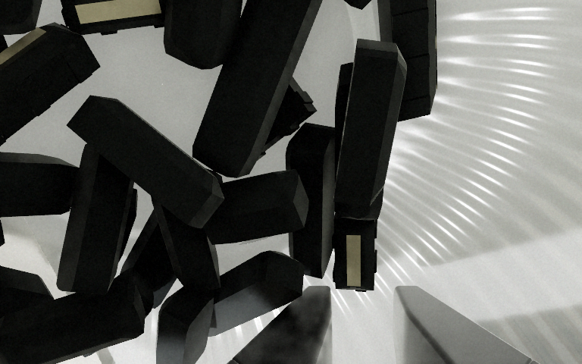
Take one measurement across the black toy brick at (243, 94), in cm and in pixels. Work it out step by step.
Physical size ≈ 2.2 cm
Edges: (243, 11), (243, 175)
Size in the image = 175 - 11 = 164 px
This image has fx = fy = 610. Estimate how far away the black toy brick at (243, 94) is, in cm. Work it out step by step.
Depth = focal length · physical size / size in the image = 610 · 2.2 / 164 = 8.2 cm
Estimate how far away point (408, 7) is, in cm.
8.1
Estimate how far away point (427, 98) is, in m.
0.09
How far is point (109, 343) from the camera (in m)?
0.09
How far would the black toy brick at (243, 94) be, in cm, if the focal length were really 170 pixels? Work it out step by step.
Depth = focal length · physical size / size in the image = 170 · 2.2 / 164 = 2.3 cm
